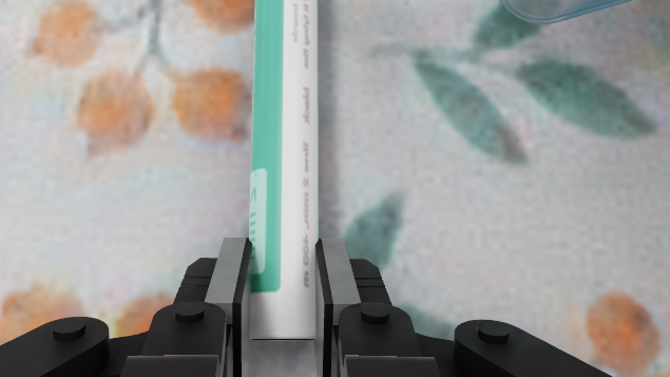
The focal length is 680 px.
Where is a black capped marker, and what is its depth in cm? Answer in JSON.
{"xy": [297, 142], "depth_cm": 15.2}
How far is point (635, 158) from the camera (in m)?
0.185
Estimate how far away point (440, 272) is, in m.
0.175
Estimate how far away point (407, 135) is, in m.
0.184
